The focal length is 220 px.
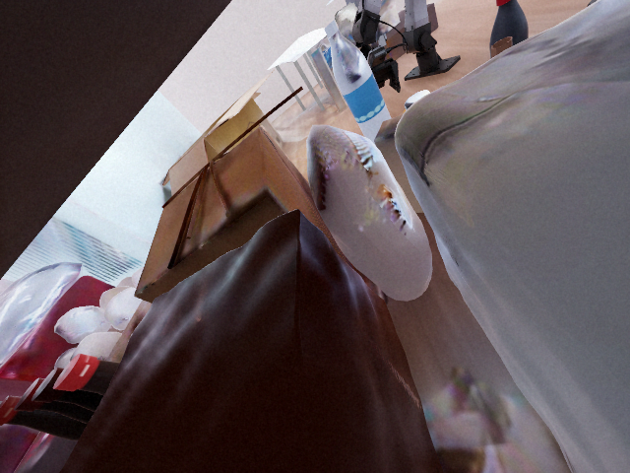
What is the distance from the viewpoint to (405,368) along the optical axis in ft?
0.981

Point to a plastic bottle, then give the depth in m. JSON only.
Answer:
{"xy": [353, 89], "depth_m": 0.563}

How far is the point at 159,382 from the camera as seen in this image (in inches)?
7.81

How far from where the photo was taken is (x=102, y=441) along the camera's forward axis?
194 millimetres

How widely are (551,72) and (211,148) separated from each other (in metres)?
1.033

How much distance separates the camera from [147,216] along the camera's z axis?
3.312 ft

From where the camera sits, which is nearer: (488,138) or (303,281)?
(488,138)

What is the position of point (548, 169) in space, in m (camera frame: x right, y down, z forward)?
(0.093, -0.026, 0.086)

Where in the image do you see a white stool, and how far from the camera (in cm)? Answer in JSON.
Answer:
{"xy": [297, 51], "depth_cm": 99.7}

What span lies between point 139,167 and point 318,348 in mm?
1353

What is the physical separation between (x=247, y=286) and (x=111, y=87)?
0.167m

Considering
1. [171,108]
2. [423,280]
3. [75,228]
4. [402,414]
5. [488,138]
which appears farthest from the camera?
[171,108]

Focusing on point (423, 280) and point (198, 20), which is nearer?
point (198, 20)

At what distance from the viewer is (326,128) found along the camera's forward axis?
7.72 inches

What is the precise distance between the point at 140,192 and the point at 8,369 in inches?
29.19

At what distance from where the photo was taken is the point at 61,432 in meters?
0.462

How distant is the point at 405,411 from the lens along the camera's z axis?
232 mm

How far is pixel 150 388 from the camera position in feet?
0.659

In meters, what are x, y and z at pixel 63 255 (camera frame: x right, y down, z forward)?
(-1.149, 0.088, 0.984)
